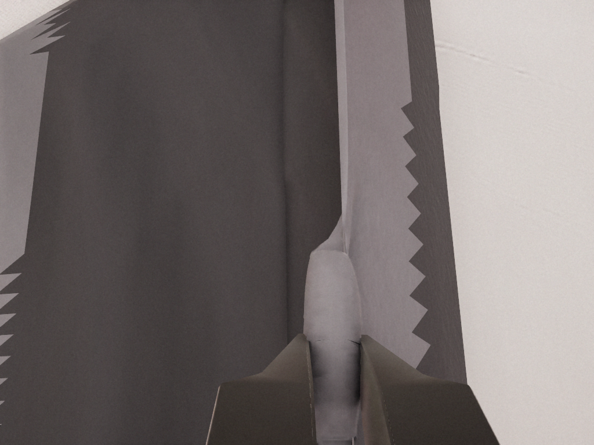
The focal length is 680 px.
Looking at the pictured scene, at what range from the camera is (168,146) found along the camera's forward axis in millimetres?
322

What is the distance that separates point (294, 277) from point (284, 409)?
19.8 centimetres

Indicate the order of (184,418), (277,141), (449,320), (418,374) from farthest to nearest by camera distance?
(277,141) > (184,418) > (449,320) > (418,374)

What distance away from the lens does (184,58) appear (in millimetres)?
341

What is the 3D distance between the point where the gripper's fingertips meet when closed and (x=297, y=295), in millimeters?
149

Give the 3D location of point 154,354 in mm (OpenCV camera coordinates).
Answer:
(-59, 55, 281)

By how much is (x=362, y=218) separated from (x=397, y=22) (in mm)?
82

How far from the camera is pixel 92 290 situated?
11.65 inches

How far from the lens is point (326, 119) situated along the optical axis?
0.292m

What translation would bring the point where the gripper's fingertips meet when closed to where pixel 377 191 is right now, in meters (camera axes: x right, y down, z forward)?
(0.013, -0.029, 0.036)

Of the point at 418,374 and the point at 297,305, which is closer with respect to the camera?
the point at 418,374

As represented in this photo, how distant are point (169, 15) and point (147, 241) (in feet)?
0.413

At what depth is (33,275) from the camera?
0.304 meters

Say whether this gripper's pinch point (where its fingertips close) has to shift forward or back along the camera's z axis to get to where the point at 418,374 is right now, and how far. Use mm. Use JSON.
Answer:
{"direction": "back", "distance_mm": 32}

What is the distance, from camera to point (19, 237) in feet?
1.030

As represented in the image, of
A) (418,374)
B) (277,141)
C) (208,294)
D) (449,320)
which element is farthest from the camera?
(277,141)

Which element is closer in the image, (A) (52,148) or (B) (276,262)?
(B) (276,262)

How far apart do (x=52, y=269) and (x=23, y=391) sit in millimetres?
54

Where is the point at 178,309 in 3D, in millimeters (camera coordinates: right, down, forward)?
(-50, 37, 288)

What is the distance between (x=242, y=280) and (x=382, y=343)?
0.473ft

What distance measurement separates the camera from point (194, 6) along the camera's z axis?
35.3 centimetres

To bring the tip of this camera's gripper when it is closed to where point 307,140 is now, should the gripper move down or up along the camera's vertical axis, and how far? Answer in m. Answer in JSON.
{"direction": "up", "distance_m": 0.057}

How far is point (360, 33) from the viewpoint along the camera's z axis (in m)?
0.174

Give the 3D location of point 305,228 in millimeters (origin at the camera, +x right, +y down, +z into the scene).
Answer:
(4, 2, 284)

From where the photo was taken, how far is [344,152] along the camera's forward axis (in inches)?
5.88

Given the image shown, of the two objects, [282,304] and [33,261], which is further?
[33,261]

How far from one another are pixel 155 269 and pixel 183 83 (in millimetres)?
98
